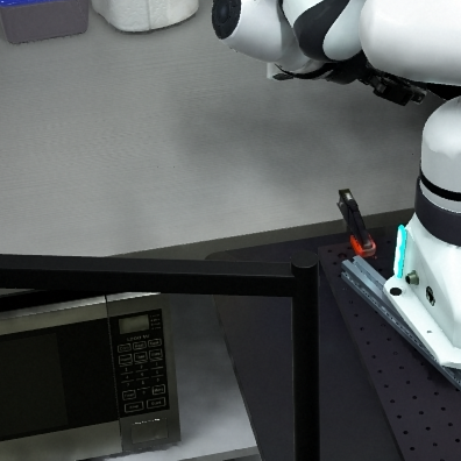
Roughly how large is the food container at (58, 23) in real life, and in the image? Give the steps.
Real span ≈ 13.2 cm
Opposite edges: (1, 25), (88, 15)
Span in pixels = √((88 − 1)² + (25 − 15)²) = 88 px
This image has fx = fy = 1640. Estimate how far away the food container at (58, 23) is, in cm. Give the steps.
Distance from the camera = focal length × real span ÷ span in pixels = 1640 × 13.2 ÷ 88 = 246.0 cm
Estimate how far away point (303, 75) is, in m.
2.136
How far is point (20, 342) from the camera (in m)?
2.211
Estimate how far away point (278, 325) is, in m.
1.931
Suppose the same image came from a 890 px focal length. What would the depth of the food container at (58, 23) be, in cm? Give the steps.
Distance from the camera = focal length × real span ÷ span in pixels = 890 × 13.2 ÷ 88 = 133.5 cm
